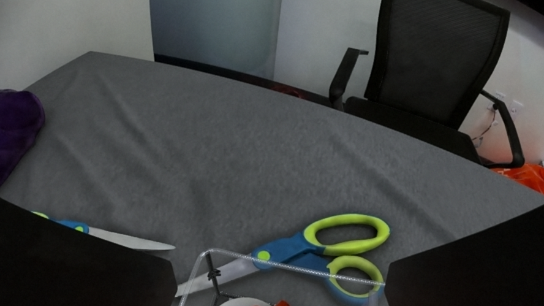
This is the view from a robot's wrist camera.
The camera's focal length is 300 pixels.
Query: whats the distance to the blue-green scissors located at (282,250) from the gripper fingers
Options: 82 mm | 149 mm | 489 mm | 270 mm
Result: 149 mm
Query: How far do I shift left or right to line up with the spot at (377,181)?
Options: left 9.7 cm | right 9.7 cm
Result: right 9.7 cm
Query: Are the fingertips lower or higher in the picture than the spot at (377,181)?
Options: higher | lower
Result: lower
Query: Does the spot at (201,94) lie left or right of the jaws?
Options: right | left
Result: left
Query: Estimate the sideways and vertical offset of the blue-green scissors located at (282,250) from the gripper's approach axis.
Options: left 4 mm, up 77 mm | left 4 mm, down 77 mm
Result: left 4 mm, down 77 mm
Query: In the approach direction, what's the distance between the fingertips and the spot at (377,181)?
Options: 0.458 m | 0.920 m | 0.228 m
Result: 0.228 m
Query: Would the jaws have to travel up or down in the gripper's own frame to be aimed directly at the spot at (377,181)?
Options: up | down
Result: down
